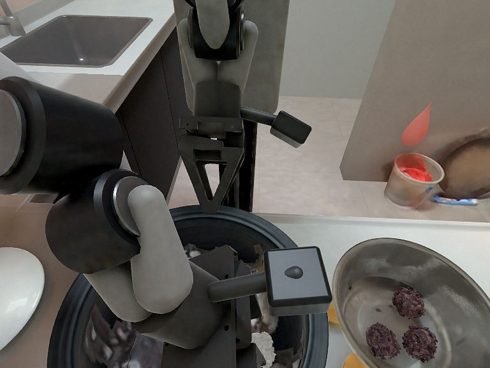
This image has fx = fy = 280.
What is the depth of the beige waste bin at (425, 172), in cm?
144.4
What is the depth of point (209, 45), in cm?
29.1
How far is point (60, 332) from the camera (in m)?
0.235
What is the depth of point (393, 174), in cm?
150.7
